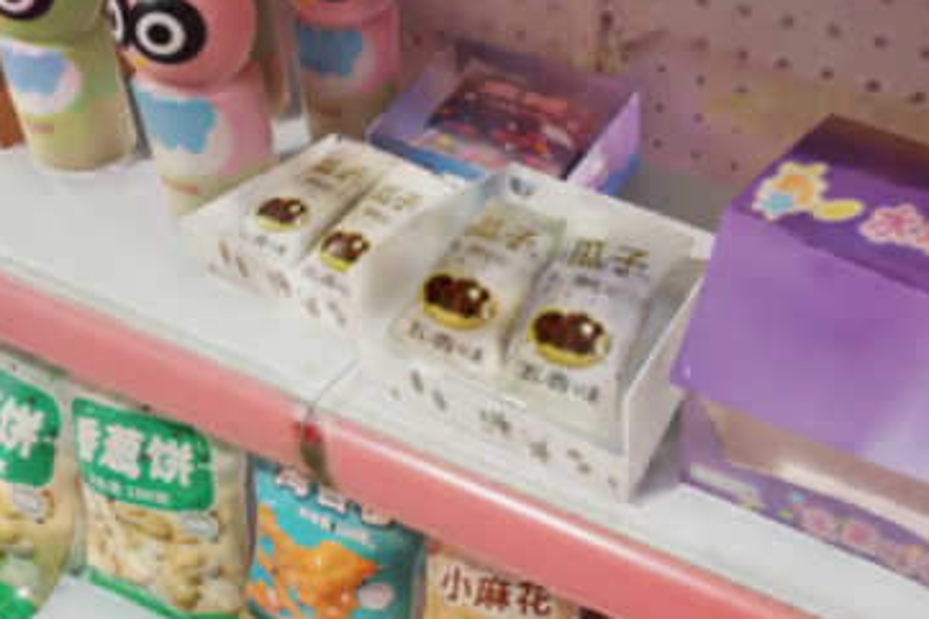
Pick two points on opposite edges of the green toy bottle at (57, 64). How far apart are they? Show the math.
Physical size ≈ 6.3 cm
Edges: (5, 75), (114, 54)
Size in the image = √((114 − 5)² + (75 − 54)²) = 111 px
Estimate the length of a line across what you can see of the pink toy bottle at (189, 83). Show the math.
Physical size ≈ 6.8 cm
Edges: (136, 100), (256, 63)
Size in the image = √((256 − 136)² + (100 − 63)²) = 126 px
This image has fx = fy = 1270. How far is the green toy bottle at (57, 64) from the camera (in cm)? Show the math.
Depth = focal length × physical size ÷ size in the image = 1270 × 6.3 ÷ 111 = 72.1 cm
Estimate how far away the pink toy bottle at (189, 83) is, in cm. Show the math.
Depth = focal length × physical size ÷ size in the image = 1270 × 6.8 ÷ 126 = 68.5 cm
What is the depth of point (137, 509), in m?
0.947
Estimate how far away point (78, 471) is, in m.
1.012
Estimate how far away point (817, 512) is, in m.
0.545
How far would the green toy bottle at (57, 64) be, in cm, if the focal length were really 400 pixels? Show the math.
Depth = focal length × physical size ÷ size in the image = 400 × 6.3 ÷ 111 = 22.7 cm
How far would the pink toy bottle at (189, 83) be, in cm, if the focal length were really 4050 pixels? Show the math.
Depth = focal length × physical size ÷ size in the image = 4050 × 6.8 ÷ 126 = 218.6 cm
